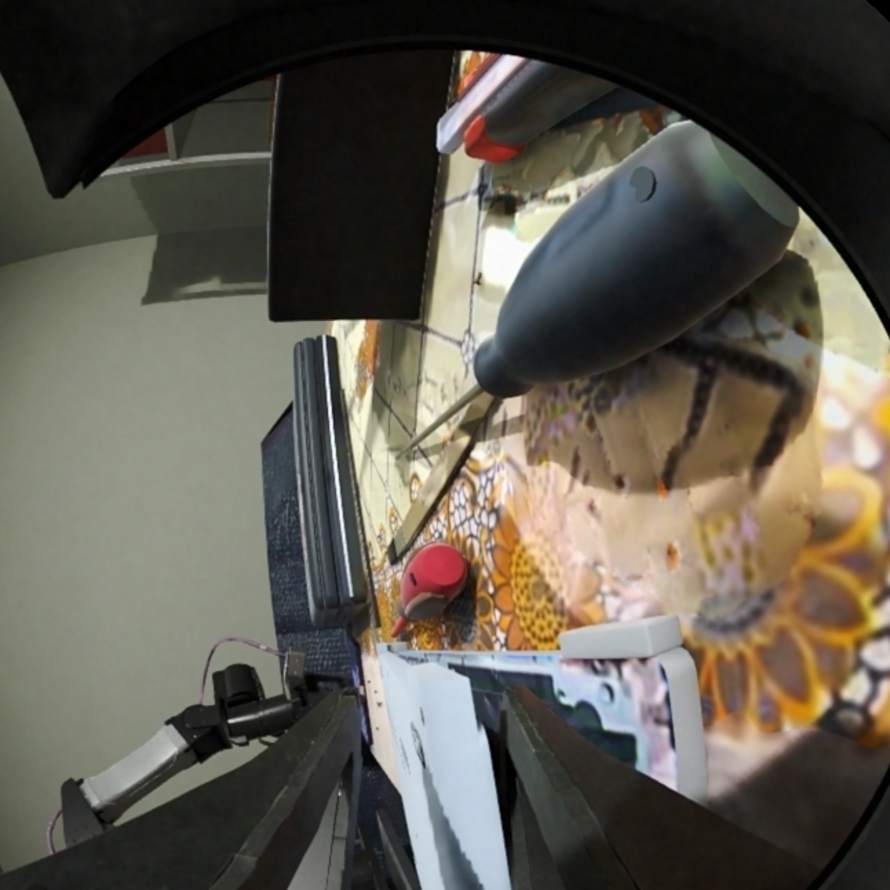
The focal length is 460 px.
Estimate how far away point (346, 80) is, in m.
0.151
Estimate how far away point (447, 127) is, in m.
0.133
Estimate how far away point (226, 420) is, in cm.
173.1
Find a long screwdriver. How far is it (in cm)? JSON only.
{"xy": [601, 273], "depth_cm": 6.2}
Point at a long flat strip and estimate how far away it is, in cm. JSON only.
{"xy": [463, 434], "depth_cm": 19.5}
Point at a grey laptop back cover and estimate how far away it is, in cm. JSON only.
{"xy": [460, 824], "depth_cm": 7.0}
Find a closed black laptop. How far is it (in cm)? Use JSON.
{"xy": [306, 469], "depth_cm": 54.6}
